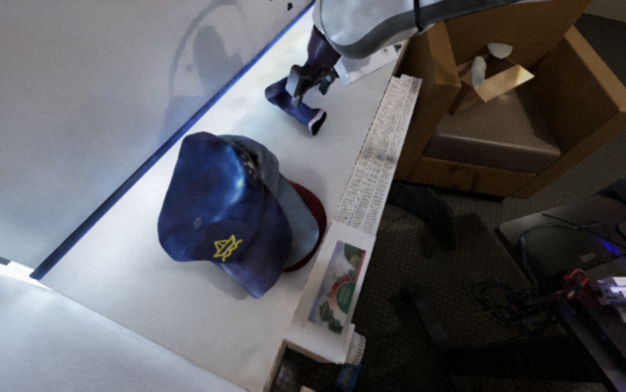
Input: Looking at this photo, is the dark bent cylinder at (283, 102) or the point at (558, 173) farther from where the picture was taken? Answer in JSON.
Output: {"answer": "point at (558, 173)"}
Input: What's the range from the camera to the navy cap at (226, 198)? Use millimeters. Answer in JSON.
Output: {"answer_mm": 350}
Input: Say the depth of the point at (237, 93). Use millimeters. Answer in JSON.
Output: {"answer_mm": 703}
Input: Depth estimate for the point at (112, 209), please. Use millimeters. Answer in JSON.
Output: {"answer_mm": 498}
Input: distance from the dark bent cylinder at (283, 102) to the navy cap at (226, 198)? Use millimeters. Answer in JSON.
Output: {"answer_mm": 375}
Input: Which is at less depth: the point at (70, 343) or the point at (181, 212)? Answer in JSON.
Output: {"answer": "point at (70, 343)"}
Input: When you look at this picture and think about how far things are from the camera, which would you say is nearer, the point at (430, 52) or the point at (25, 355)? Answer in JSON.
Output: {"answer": "point at (25, 355)"}
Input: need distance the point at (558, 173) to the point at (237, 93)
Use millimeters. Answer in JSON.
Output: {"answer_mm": 1458}
